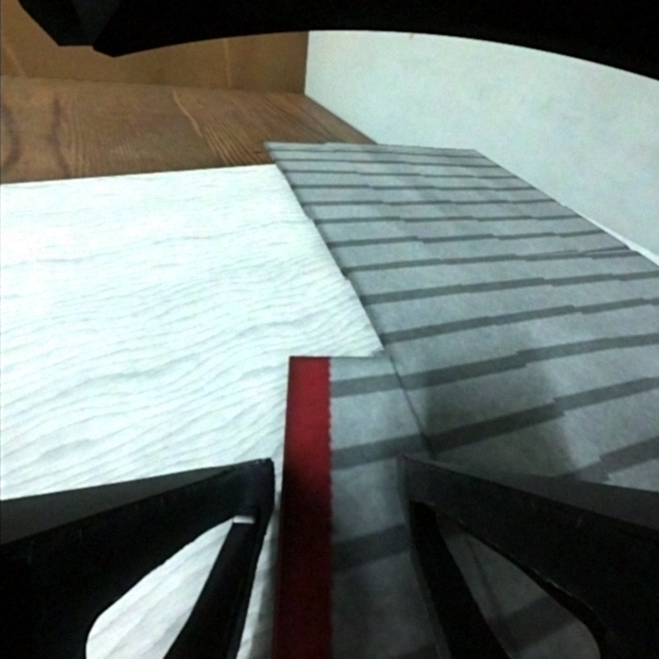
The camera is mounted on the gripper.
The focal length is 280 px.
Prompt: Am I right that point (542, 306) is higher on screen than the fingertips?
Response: Yep.

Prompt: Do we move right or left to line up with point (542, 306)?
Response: right

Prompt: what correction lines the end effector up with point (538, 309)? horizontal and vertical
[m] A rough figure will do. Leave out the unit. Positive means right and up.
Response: 0.13, 0.06

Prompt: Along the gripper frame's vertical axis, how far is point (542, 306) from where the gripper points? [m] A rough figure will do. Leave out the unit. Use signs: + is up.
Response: 0.06

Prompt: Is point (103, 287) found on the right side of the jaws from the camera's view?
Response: Nope.

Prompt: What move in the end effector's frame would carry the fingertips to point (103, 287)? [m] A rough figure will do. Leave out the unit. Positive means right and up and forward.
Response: -0.11, 0.06, 0.05

